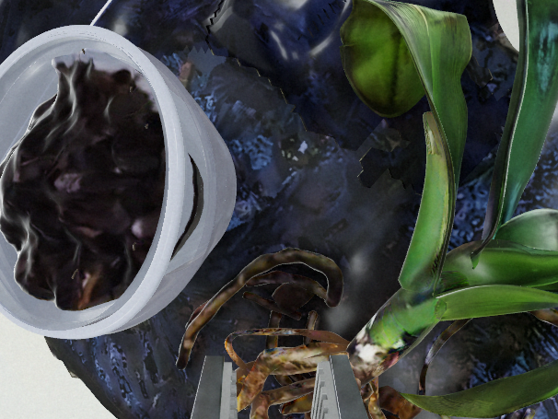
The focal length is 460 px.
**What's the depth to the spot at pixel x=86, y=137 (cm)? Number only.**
19.9

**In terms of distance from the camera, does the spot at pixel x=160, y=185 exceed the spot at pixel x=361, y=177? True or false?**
False

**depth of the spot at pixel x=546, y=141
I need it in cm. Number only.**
22.8

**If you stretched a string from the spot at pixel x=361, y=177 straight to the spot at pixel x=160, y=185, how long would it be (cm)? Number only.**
11.3

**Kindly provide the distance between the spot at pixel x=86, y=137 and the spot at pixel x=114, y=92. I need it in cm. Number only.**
2.4

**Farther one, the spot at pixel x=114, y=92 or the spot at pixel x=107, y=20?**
spot at pixel x=107, y=20

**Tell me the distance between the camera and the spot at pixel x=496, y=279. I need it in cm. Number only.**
18.9

